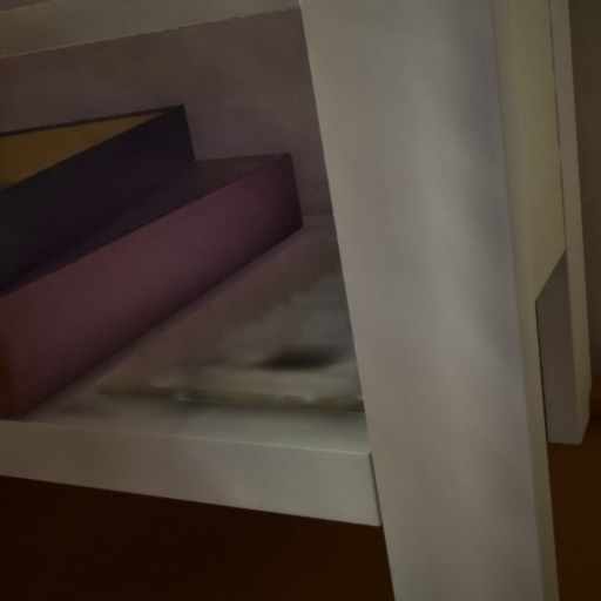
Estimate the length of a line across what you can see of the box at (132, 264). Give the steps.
True span ≈ 6.2 cm
Edges: (103, 221), (168, 317)
Apparent span = √((168 - 103)² + (317 - 221)²) = 116 px
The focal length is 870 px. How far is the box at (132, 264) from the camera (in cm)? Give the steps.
Depth = focal length × true span / apparent span = 870 × 6.2 / 116 = 46.5 cm
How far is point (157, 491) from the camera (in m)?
0.35
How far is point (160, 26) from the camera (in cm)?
28.4
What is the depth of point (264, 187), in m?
0.55
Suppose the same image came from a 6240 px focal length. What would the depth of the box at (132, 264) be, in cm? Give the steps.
Depth = focal length × true span / apparent span = 6240 × 6.2 / 116 = 333.5 cm
